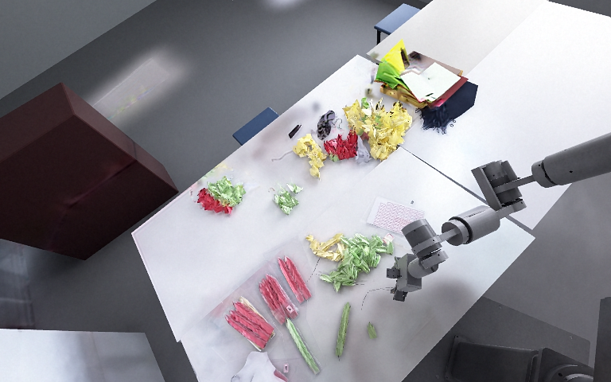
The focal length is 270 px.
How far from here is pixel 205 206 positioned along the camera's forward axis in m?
1.289

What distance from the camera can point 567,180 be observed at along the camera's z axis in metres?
0.579

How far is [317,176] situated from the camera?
125.8 cm

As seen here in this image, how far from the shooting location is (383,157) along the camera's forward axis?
1215mm

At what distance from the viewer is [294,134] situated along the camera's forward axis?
4.593 ft

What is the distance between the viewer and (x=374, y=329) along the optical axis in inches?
35.89

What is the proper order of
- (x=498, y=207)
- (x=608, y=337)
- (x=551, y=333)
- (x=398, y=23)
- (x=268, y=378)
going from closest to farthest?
(x=608, y=337)
(x=498, y=207)
(x=268, y=378)
(x=551, y=333)
(x=398, y=23)

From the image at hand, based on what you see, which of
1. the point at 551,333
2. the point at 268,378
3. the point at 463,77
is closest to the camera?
the point at 268,378

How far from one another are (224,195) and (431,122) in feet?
3.349

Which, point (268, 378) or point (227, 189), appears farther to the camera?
point (227, 189)

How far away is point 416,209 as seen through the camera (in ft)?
3.523

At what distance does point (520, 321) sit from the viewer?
110.8 cm

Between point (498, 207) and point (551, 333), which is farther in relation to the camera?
point (551, 333)

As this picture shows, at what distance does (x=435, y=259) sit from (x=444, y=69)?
1114 mm

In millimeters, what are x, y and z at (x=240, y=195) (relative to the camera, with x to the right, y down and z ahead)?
(-308, 21, 1280)

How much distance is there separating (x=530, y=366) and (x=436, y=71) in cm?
122.2

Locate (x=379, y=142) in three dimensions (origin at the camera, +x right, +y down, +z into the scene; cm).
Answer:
(34.4, -22.3, 124.8)

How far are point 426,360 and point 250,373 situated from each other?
72.4cm

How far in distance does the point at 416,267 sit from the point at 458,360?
0.676 m

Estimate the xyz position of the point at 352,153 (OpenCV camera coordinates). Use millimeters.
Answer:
(216, -169, 1232)

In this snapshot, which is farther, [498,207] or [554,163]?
[498,207]

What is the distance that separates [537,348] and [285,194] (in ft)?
3.873

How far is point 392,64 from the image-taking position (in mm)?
1383
